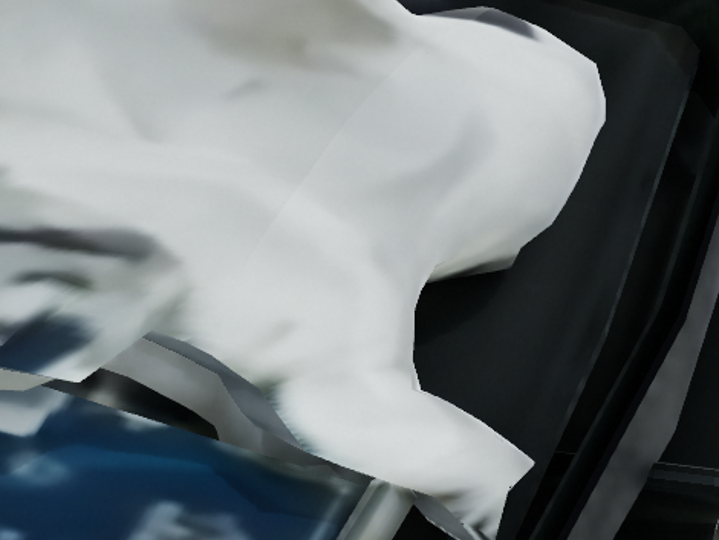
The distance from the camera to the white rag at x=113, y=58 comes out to 0.729 metres.
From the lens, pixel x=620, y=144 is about 0.772 metres away.
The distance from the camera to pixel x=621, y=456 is 0.726 metres.
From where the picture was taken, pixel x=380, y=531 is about 0.701 metres away.
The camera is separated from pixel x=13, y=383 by 0.728 metres.
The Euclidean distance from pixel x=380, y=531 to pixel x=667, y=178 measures 0.111 metres.
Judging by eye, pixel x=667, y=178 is 0.797 metres from the camera.
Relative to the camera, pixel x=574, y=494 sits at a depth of 0.716 metres.
